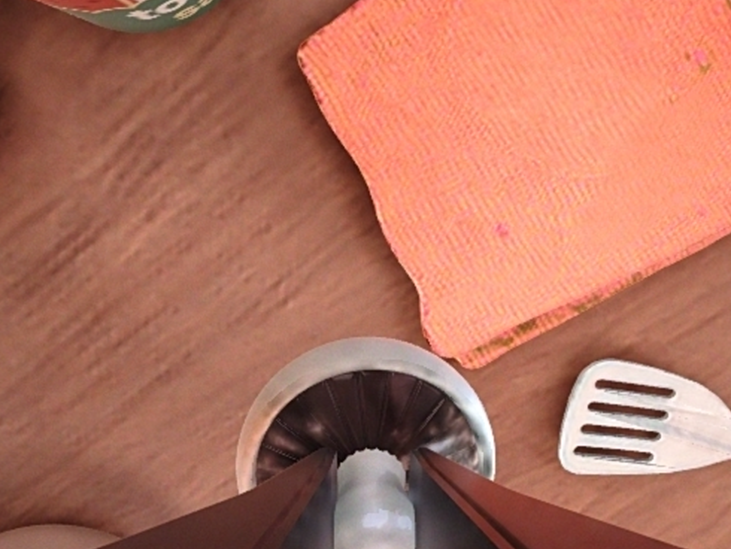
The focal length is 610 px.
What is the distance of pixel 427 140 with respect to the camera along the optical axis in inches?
6.23

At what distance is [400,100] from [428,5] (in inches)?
0.94

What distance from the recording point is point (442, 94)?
0.511ft

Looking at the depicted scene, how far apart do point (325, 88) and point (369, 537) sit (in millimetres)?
110

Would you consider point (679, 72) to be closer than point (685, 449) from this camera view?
Yes

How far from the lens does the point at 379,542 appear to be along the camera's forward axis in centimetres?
8.5

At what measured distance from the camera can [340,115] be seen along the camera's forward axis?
15.7 centimetres

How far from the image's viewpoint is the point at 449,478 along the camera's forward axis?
0.218 ft

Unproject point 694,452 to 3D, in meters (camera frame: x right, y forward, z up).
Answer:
(0.099, 0.185, -0.054)

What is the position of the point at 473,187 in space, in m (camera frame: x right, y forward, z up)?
(0.028, 0.161, 0.023)

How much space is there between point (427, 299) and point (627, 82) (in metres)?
0.075

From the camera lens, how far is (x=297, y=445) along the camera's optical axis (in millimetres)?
101

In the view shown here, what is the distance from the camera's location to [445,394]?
103 millimetres

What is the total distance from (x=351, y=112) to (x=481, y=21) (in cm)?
3.9

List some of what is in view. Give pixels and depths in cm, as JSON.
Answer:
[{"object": "orange cloth", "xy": [566, 160], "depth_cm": 15.9}]

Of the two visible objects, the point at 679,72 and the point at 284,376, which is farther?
the point at 679,72

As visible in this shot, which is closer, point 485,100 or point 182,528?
point 182,528

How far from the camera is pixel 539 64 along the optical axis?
0.505ft
